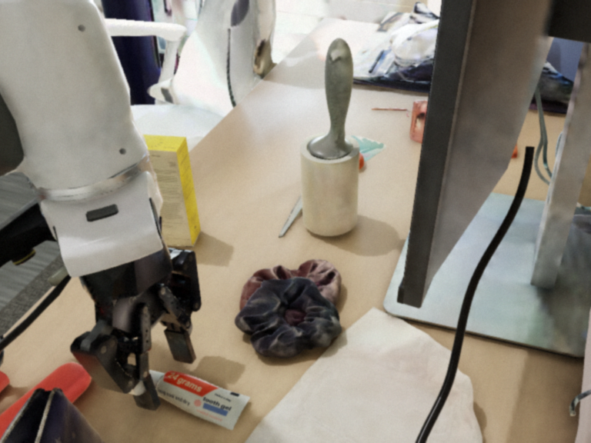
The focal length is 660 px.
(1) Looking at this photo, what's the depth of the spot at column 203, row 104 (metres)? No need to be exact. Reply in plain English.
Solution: The estimated depth of the spot at column 203, row 104 from the camera is 1.63 metres.
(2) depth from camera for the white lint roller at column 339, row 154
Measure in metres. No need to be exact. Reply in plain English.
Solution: In this image, the depth of the white lint roller at column 339, row 154 is roughly 0.73 metres.
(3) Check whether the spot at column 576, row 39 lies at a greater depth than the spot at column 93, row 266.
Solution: yes
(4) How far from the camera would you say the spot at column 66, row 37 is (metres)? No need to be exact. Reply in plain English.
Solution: The camera sees the spot at column 66, row 37 at a depth of 0.41 metres.
